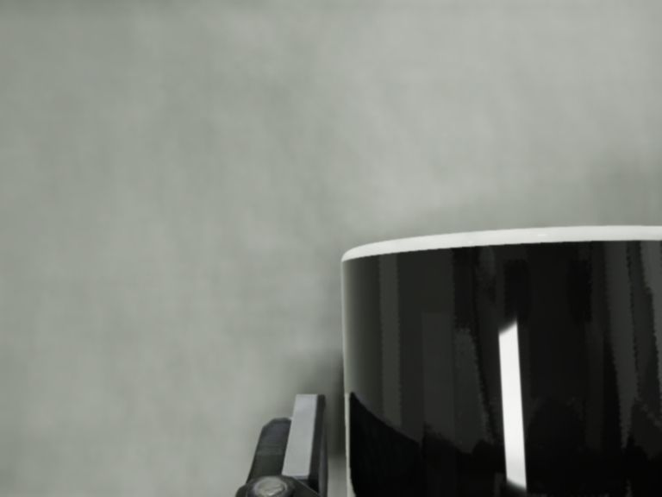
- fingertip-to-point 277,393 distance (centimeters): 5.6
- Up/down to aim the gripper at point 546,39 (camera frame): up
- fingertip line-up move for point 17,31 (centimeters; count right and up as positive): -11.8, 9.1
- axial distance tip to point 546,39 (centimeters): 6.2
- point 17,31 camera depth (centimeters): 16.1
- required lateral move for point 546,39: right
